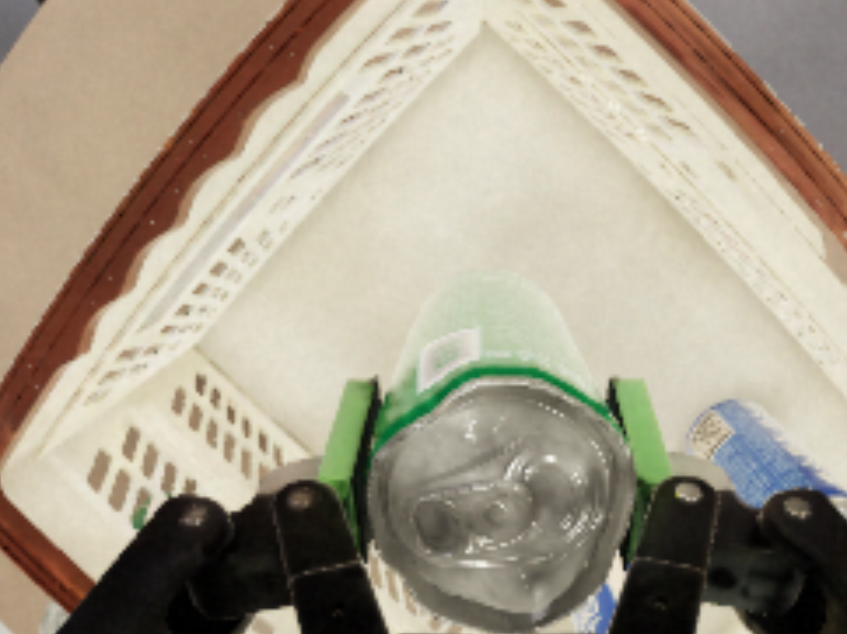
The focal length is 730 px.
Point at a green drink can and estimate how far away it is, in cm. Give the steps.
Pixel: (509, 390)
Endpoints: (380, 409), (632, 507)
Apparent size = sqrt((632 - 380)^2 + (507 - 409)^2) = 270 px
Actual size ≈ 5.1 cm
Distance from the camera = focal length * actual size / apparent size = 730 * 5.1 / 270 = 13.8 cm
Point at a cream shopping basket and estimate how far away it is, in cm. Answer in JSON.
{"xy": [407, 176], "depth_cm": 36.7}
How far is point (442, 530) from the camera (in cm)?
12.9
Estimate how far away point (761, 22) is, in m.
1.19
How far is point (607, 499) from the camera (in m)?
0.13
